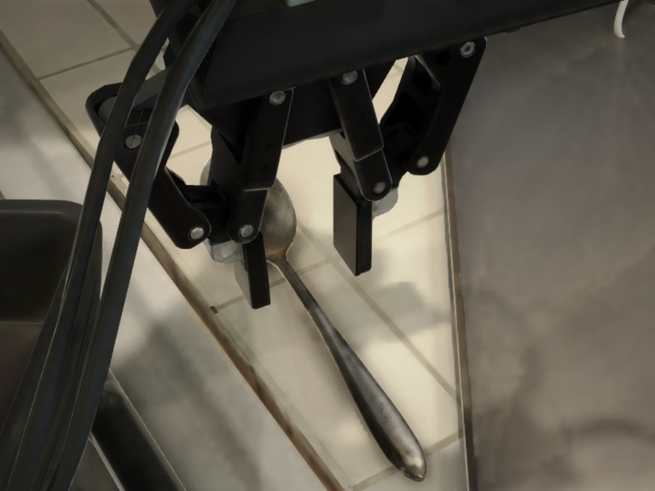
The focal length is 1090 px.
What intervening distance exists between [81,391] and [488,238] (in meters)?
0.282

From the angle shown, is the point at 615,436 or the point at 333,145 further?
the point at 333,145

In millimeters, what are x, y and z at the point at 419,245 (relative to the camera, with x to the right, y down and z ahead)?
(41, 0, 490)

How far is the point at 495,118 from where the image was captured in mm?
532

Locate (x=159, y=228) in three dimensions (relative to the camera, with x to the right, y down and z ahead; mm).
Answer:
(-79, -8, 509)

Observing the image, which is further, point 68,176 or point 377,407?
point 68,176

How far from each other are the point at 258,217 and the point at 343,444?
0.092 meters

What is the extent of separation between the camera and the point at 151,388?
44.5 cm

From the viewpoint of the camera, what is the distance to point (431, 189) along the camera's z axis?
0.520 metres

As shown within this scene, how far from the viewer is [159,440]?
424 millimetres

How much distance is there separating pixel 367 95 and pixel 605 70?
23.7 cm

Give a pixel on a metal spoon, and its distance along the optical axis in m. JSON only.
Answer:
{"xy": [410, 460], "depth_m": 0.396}

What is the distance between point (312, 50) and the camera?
0.242 metres

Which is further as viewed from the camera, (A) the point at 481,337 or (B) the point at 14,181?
(B) the point at 14,181

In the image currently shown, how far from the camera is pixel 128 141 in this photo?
0.340 meters

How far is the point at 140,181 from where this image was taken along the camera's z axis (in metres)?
0.214

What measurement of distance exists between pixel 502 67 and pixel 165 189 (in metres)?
0.263

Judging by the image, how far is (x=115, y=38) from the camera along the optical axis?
0.642 metres
